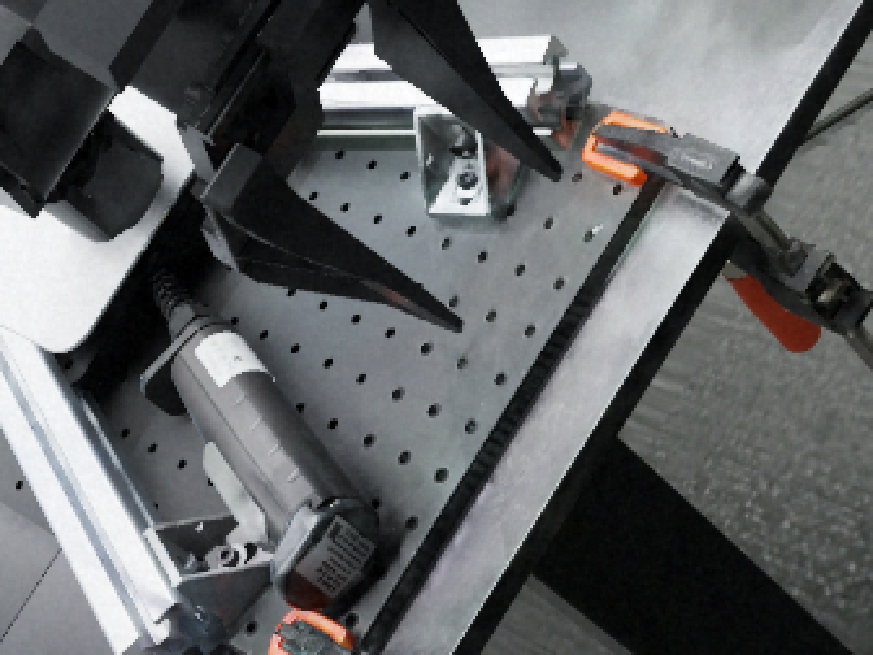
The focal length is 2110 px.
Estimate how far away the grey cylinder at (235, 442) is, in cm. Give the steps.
True span: about 5.2 cm
Opposite edges: (202, 465), (293, 405)
Span in the image = sqrt((293 - 202)^2 + (465 - 405)^2) = 109 px
Distance from the camera = focal length * true span / span in the image = 2110 * 5.2 / 109 = 100.7 cm
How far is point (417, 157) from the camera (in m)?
1.041
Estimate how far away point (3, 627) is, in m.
1.084
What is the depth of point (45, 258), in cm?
111.0
